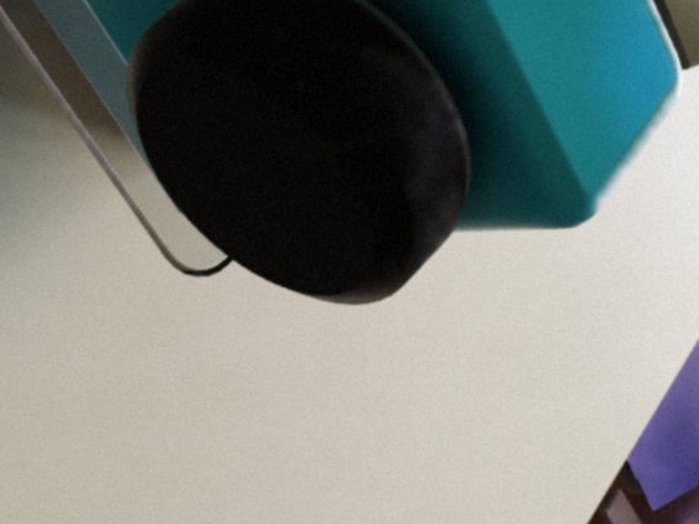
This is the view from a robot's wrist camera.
farther from lens, the spot at (30,394) or the spot at (544,336): the spot at (544,336)
the spot at (316,315) depth (from camera): 517 mm
camera-to-spot at (140,232) distance: 462 mm
the spot at (283,440) depth value: 505 mm
the spot at (20,123) camera depth: 430 mm
the spot at (267,15) depth (from camera): 245 mm
dist the spot at (267,15) to the spot at (30,394): 226 mm
Distance (the spot at (140,232), the spot at (283,440)): 102 mm
